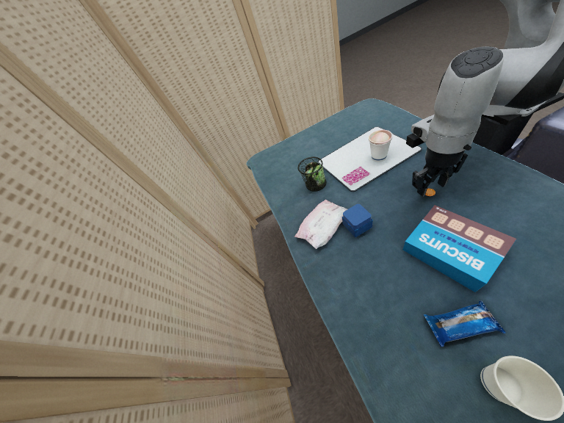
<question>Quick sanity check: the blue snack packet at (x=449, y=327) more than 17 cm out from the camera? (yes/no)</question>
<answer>yes</answer>
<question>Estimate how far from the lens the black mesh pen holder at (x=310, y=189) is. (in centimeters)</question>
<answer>78.6</answer>
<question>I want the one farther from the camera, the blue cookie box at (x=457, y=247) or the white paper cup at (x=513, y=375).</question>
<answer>blue cookie box</answer>
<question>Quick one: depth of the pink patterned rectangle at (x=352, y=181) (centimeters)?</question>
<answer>74.2</answer>
